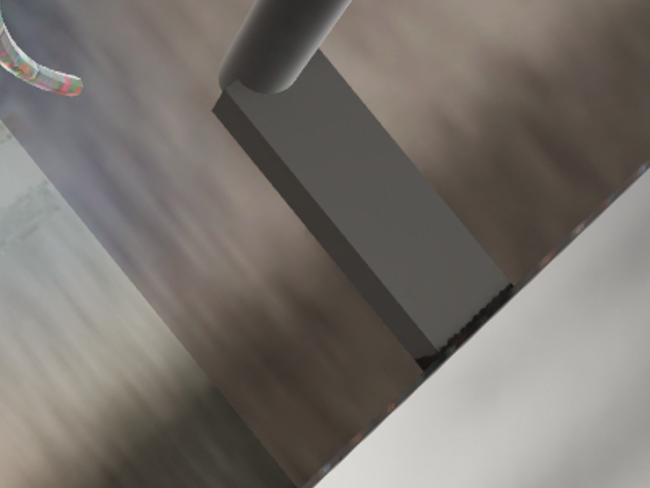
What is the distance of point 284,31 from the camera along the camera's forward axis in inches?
23.80

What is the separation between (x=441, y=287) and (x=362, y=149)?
0.074 metres

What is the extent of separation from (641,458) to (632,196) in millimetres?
121

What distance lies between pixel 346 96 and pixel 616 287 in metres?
0.152

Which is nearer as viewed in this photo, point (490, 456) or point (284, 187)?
point (490, 456)

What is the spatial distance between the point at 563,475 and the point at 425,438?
0.212ft

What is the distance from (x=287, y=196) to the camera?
0.686 metres

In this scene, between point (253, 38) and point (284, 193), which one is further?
point (284, 193)

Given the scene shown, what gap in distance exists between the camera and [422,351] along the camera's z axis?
675 millimetres

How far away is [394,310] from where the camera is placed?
0.671 meters

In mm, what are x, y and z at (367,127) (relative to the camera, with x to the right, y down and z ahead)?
(20, -54, 679)

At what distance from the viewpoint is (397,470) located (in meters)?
0.616

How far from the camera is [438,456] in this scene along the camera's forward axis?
2.042 ft

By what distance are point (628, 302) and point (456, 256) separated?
8.0 centimetres

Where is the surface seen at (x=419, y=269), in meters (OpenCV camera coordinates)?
(0.043, 0.012, 0.669)

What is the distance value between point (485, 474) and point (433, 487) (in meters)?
0.024

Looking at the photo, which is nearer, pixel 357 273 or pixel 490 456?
pixel 490 456

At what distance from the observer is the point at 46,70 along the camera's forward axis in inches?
12.43

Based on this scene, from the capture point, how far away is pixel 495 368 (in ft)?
2.098

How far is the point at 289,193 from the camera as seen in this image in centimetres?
68.2

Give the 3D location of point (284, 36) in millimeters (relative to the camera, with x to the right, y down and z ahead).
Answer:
(-17, -87, 608)
